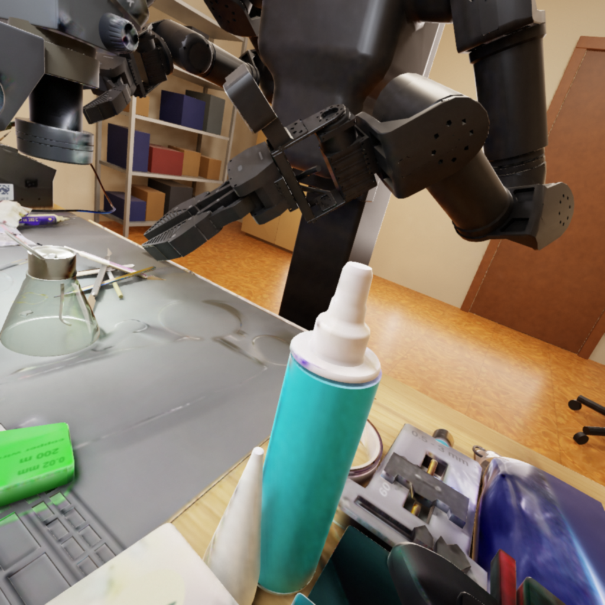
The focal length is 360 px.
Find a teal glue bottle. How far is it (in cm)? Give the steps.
Position in the image: (324, 457)
Edges: (274, 419), (360, 438)
Size in pixels = sqrt((360 - 274)**2 + (438 - 419)**2) = 88 px
True size ~ 4.2 cm
Distance from the camera = focal length * true size / size in pixels = 360 * 4.2 / 88 = 17.2 cm
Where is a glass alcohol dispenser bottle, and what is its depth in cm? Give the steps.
Position in the image: (43, 308)
Edges: (49, 356), (53, 245)
Size in pixels = sqrt((53 - 49)**2 + (356 - 245)**2) = 111 px
True size ~ 10.3 cm
Distance from the camera = focal length * true size / size in pixels = 360 * 10.3 / 111 = 33.4 cm
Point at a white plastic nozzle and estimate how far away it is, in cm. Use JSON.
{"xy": [243, 561], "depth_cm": 17.8}
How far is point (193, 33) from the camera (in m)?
0.745
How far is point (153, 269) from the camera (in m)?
0.546
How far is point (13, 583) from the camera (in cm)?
17.9
